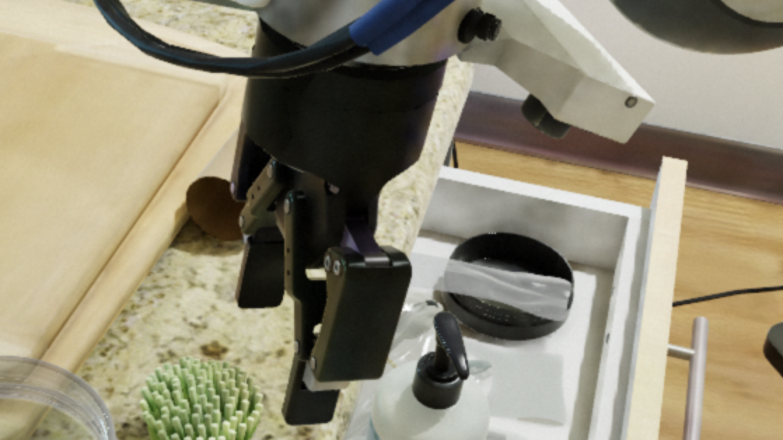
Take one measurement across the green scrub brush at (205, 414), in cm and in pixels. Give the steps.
Physical size ~ 6.2 cm
Endpoints: (140, 405), (257, 422)
Size in the image = sqrt((257 - 140)**2 + (422 - 405)**2) = 118 px
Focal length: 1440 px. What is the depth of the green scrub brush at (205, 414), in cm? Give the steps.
Distance = focal length * physical size / size in the image = 1440 * 6.2 / 118 = 75.7 cm
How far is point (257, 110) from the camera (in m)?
0.552
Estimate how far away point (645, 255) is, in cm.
103.8
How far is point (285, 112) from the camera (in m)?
0.539
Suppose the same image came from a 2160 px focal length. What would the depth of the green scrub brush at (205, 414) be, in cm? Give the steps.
Distance = focal length * physical size / size in the image = 2160 * 6.2 / 118 = 113.5 cm
